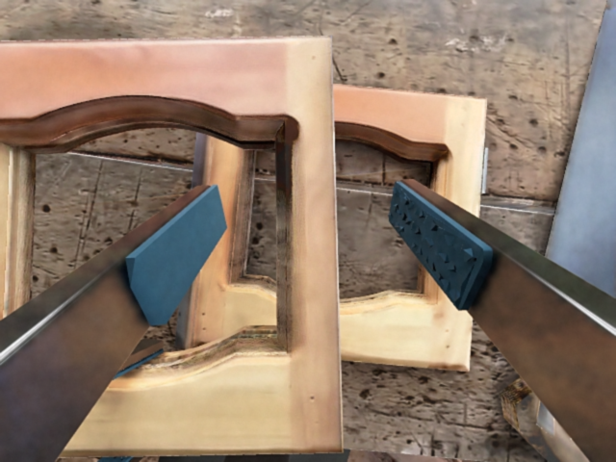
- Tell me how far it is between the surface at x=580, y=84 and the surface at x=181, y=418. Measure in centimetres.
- 51.8 cm.
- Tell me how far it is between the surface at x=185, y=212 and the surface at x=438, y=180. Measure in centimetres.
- 25.4 cm.
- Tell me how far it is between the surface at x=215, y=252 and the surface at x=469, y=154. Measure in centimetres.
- 28.7 cm.
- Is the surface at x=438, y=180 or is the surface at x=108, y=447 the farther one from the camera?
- The surface at x=438, y=180.
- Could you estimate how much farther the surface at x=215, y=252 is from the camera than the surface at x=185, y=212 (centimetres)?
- 16.9 cm.
